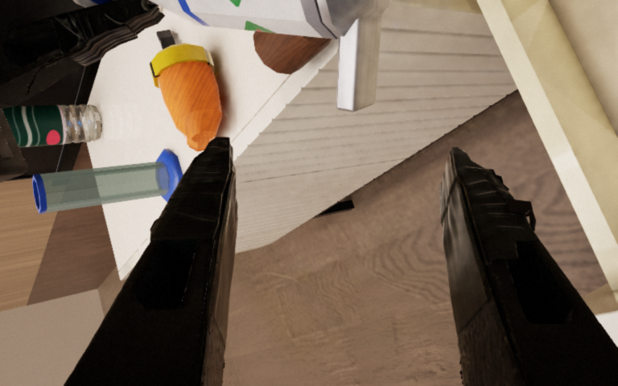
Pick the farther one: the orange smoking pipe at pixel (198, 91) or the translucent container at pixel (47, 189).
The translucent container

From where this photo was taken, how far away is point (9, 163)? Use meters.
Around 0.18 metres

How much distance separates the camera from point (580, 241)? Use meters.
Around 0.65 metres

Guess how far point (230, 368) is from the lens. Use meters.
Around 1.61 metres

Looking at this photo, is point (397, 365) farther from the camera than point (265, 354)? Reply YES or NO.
NO

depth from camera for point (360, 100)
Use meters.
Around 0.12 metres

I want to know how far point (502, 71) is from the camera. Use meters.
Around 0.48 metres

